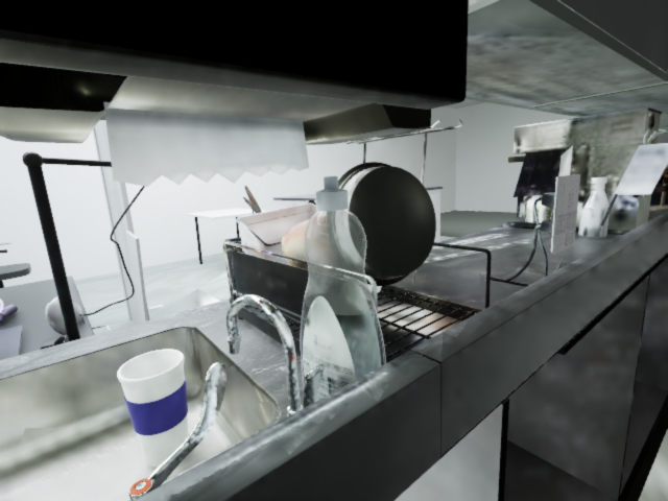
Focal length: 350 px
For this image, determine the depth of the white cup at x=152, y=371.
(1) 57.1 centimeters
(2) 108.8 centimeters
(1) 57.1 centimeters
What depth does the camera see the spot at pixel x=53, y=427 at?
(1) 28.8 centimeters
(2) 6.9 centimeters
(3) 14.1 centimeters
(4) 59.0 centimeters
(4) 59.0 centimeters
Which one is less deep in the scene, the spot at pixel x=573, y=414 or the tap handle at x=205, y=423?
(1) the spot at pixel x=573, y=414
(2) the tap handle at x=205, y=423
(2) the tap handle at x=205, y=423
What depth would a depth sensor at the camera report for the small faucet at x=243, y=300?
(1) 19.9 centimeters
(2) 64.8 centimeters
(3) 35.9 centimeters
(3) 35.9 centimeters
Measure the spot at pixel x=573, y=414 to the white cup at x=152, y=371, straight line.
(1) 126.8 centimeters
(2) 63.9 centimeters
(3) 251.7 centimeters
(4) 499.4 centimeters
(1) 126.8 centimeters
How far back from the lens is the spot at pixel x=204, y=342?
(1) 465.8 centimeters
(2) 243.7 centimeters
(3) 66.7 centimeters
(4) 127.5 centimeters
(3) 66.7 centimeters
Depth check: which is nearer the camera, the spot at pixel x=276, y=278 or the spot at pixel x=321, y=442?
(1) the spot at pixel x=276, y=278
(2) the spot at pixel x=321, y=442
(2) the spot at pixel x=321, y=442
depth from camera for the spot at pixel x=73, y=380
(1) 12.5 centimeters
(2) 5.7 centimeters
(3) 27.4 centimeters
(4) 60.2 centimeters
(4) 60.2 centimeters
